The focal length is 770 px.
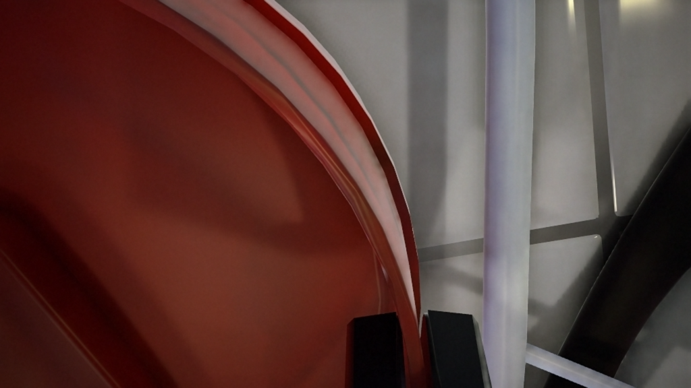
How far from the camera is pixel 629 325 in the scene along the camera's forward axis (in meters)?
0.159

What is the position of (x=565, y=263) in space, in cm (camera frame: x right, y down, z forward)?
(4.7, 1.5, 16.4)

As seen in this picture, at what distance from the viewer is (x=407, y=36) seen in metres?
0.148

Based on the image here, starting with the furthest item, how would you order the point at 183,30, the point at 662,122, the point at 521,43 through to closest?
the point at 662,122 → the point at 521,43 → the point at 183,30

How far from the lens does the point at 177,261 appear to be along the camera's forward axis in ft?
0.417

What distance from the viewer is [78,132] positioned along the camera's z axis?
11.9cm

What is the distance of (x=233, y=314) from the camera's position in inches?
5.14

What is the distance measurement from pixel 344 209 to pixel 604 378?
5.7 centimetres

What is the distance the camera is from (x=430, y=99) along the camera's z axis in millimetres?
152

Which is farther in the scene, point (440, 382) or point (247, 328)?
point (247, 328)

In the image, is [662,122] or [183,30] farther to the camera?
[662,122]

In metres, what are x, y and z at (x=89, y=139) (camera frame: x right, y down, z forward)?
(-0.040, -0.009, 0.119)

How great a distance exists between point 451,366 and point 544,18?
0.268 feet

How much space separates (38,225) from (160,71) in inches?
1.33

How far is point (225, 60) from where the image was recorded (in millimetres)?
77

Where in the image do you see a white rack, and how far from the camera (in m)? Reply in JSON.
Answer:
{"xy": [507, 81], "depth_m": 0.119}

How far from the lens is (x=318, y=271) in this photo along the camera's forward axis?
12.7cm

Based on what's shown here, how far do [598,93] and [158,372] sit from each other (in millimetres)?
99
